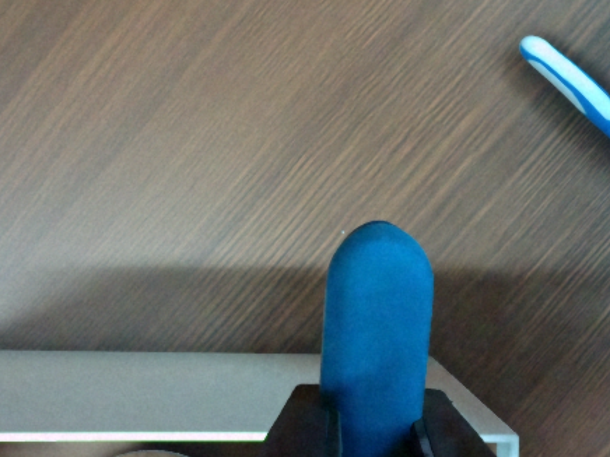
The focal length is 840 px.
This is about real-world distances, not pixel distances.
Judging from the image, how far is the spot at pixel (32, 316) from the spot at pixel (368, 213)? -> 0.133 meters.
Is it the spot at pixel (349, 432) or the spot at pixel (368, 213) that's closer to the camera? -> The spot at pixel (349, 432).
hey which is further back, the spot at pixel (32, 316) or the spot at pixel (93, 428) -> The spot at pixel (32, 316).
